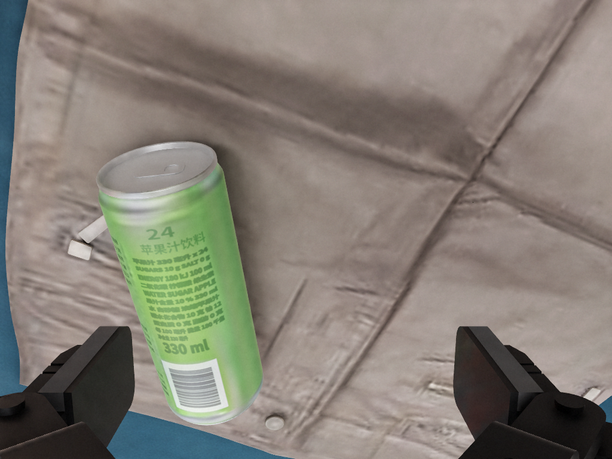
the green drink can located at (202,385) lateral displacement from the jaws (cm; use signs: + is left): +4.9
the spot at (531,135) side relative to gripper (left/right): right
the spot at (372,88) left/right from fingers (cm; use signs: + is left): -3.6
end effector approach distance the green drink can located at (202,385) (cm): 11.7
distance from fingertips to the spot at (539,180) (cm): 19.6
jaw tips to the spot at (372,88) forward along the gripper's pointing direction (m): 0.128
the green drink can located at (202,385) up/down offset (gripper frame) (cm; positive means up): -7.3
